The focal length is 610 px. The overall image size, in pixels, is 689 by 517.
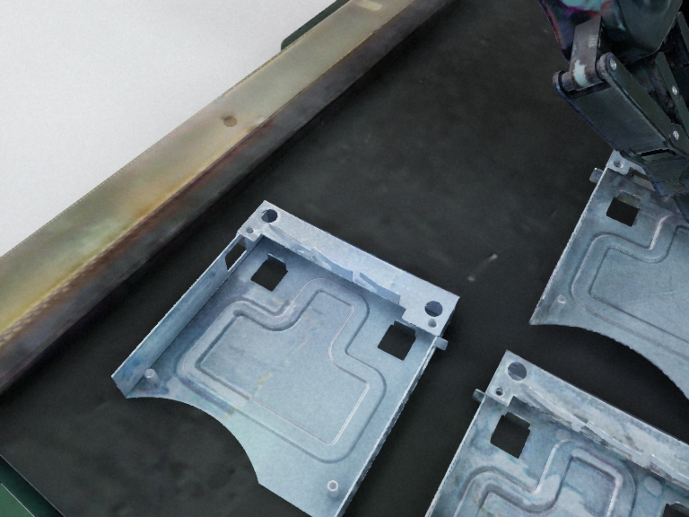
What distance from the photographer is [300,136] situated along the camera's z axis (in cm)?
36.4

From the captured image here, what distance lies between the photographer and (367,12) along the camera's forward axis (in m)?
0.441

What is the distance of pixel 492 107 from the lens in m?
0.393

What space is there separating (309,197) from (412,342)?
0.104 meters

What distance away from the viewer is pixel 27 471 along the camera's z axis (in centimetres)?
25.2

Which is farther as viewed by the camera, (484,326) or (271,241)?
(271,241)

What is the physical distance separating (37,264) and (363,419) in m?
0.180

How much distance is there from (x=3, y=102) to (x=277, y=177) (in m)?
0.233

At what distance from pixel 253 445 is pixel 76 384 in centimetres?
8.6

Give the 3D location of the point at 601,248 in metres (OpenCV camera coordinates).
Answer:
(0.125, -0.005, 0.296)

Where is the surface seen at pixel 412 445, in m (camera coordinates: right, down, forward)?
(0.029, 0.081, 0.264)

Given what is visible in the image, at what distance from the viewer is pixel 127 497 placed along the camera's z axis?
0.247 metres

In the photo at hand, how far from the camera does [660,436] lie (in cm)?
24.6

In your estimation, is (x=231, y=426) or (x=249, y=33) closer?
(x=231, y=426)

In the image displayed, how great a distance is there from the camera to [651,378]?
0.286 meters

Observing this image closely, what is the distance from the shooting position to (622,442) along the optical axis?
0.244 metres

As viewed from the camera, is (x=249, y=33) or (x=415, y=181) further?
(x=249, y=33)
